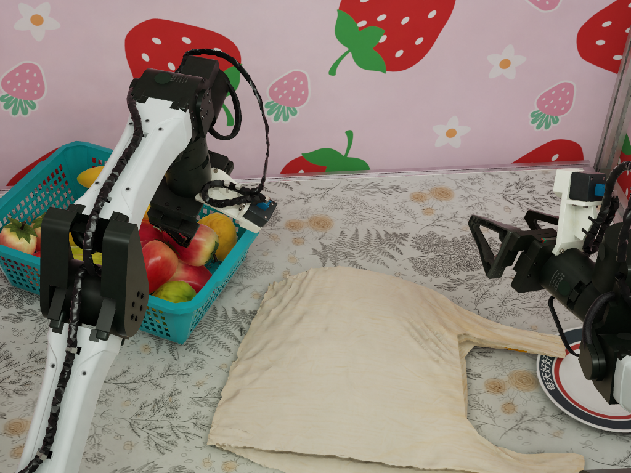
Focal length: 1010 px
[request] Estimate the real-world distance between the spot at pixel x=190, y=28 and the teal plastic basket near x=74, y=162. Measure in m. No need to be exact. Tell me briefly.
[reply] About 0.3 m apart.
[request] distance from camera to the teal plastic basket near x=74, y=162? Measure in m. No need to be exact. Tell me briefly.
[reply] 1.5 m from the camera.
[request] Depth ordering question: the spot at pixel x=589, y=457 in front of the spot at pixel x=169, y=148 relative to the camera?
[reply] no
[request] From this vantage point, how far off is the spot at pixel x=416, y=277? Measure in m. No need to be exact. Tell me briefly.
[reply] 1.5 m or so.
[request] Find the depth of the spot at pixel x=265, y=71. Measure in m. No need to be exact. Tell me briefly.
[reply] I'd estimate 1.6 m.
